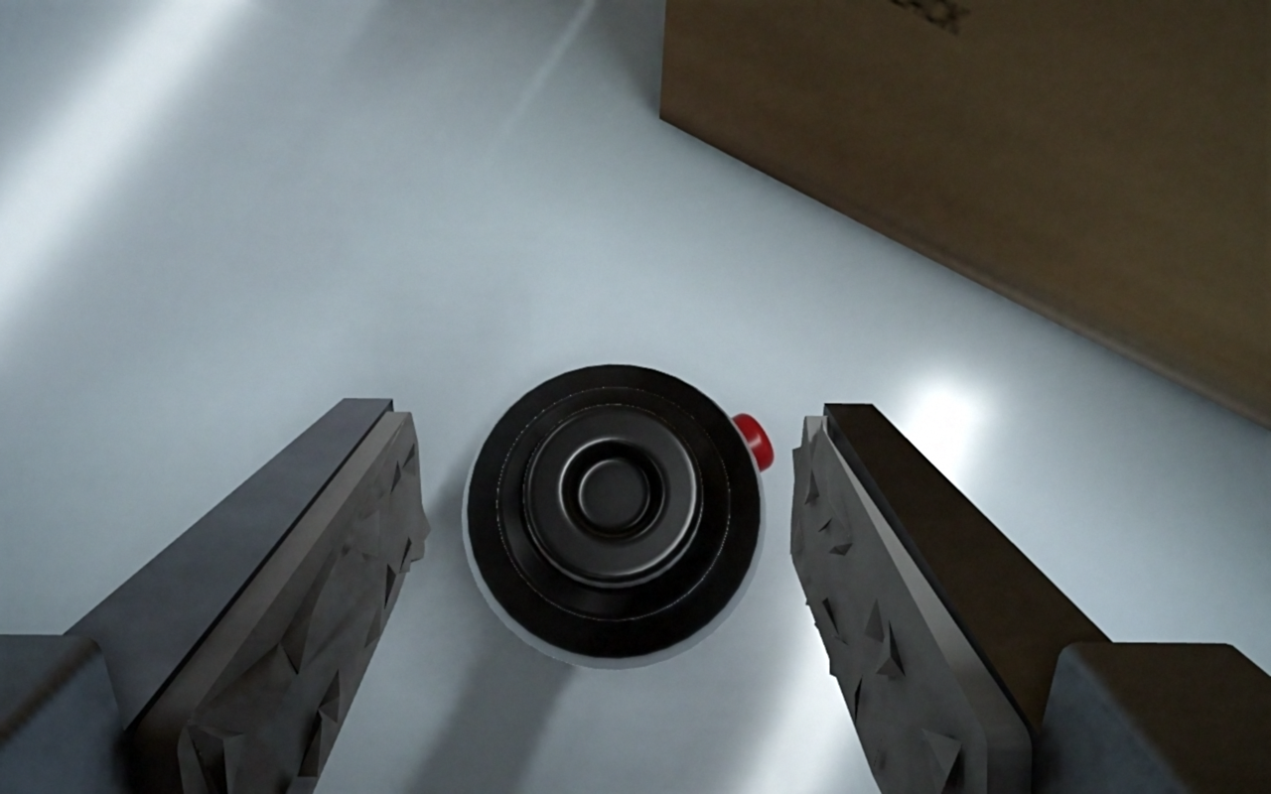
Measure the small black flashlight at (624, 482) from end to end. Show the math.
Physical size ~ 3.7 cm
Edge pixels: (565, 661), (662, 372)
Size in the image = sqrt((662 - 565)**2 + (661 - 372)**2) = 305 px
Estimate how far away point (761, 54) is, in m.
0.133
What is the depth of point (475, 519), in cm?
9.3
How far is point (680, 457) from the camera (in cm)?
8.3
